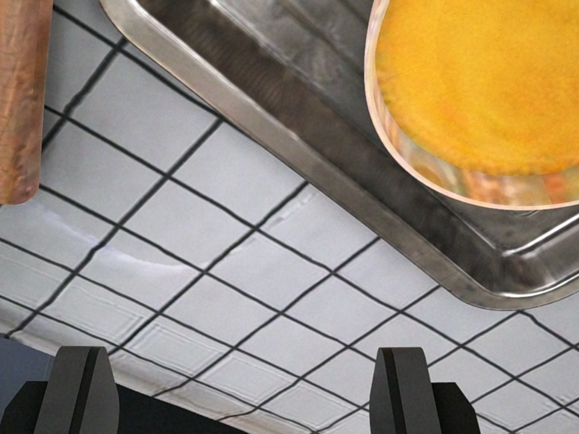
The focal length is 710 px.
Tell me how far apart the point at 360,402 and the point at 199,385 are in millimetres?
95

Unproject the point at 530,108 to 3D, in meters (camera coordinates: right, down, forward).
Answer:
(0.076, -0.034, 0.227)

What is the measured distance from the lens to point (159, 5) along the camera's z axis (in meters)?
0.228

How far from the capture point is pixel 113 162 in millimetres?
289

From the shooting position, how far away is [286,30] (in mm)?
250

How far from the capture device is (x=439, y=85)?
219 millimetres

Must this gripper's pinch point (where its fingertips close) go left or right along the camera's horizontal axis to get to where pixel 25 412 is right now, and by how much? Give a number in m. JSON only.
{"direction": "left", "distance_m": 0.033}

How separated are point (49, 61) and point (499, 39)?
15.6 cm

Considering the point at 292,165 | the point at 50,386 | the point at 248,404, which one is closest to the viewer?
the point at 50,386

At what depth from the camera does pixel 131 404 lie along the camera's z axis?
0.537 m

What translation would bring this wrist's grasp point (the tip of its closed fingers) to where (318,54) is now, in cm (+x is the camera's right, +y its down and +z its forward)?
(1.8, -8.9, 13.8)

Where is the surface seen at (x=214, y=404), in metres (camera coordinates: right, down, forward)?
(-0.044, 0.110, 0.415)

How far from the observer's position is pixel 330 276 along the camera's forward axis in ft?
1.119

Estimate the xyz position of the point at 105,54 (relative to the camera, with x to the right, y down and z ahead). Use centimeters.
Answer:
(-6.7, -5.9, 25.6)

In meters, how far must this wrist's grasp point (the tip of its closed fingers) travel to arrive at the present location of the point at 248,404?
0.308

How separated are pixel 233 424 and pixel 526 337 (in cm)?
17.9

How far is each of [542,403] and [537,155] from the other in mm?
239

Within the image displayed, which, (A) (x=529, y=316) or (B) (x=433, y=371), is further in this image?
(B) (x=433, y=371)

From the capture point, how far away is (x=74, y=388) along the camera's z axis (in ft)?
0.352

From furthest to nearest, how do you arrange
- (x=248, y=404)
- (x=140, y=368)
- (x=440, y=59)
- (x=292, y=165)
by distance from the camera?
(x=248, y=404) → (x=140, y=368) → (x=292, y=165) → (x=440, y=59)

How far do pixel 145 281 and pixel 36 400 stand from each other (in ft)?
0.755

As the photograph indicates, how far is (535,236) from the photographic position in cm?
32.5

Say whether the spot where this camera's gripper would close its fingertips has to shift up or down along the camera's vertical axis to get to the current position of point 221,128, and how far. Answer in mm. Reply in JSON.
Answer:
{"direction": "up", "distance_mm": 65}

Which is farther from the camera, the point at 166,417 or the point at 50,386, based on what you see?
the point at 166,417

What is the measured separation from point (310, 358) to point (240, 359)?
3.8 cm

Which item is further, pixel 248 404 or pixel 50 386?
pixel 248 404

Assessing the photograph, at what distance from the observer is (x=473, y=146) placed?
0.770 ft
